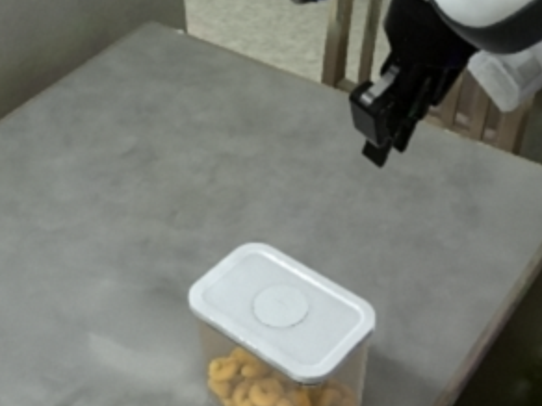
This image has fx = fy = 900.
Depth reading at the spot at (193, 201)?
~117 centimeters

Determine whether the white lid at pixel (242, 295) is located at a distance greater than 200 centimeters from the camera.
no

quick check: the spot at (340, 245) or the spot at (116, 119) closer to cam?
the spot at (340, 245)

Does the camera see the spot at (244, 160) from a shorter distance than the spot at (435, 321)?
no

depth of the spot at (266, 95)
~134 centimeters

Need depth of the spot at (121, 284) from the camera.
~106 centimeters

